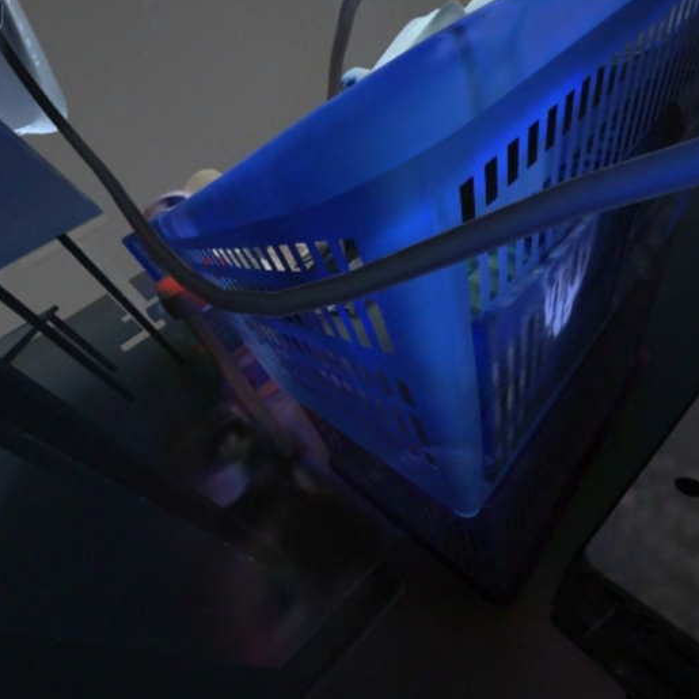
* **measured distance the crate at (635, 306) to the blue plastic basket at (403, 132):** 54.6 cm.
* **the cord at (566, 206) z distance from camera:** 3.2 cm.
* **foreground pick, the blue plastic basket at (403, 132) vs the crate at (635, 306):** The blue plastic basket.
